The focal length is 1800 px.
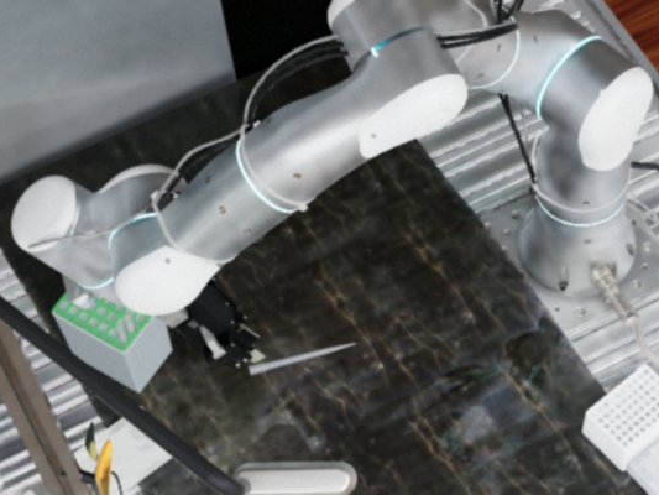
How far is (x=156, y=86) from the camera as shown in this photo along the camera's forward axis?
2.68m

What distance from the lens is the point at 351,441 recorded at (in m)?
2.42

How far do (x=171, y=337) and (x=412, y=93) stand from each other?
2.644 ft

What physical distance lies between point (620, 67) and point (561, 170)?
17.6 centimetres

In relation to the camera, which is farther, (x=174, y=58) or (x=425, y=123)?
(x=174, y=58)

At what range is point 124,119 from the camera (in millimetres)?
2706

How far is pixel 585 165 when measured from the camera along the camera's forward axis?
7.343 feet

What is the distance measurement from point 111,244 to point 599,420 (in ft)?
2.43

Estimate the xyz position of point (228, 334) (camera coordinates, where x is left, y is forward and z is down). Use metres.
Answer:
(0.131, 2.336, 0.113)

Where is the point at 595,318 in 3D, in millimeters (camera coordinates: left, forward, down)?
(-366, 2472, 98)

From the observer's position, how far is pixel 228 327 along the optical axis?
2.34 metres

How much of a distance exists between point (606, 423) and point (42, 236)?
2.545ft

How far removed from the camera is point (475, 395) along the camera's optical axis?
8.013 feet

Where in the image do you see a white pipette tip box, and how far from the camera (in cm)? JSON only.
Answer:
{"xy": [657, 434], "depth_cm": 235.7}

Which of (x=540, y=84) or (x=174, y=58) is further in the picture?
(x=174, y=58)

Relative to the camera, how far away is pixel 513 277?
2514mm

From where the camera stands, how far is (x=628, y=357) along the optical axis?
2458mm

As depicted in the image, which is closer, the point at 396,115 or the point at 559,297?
the point at 396,115
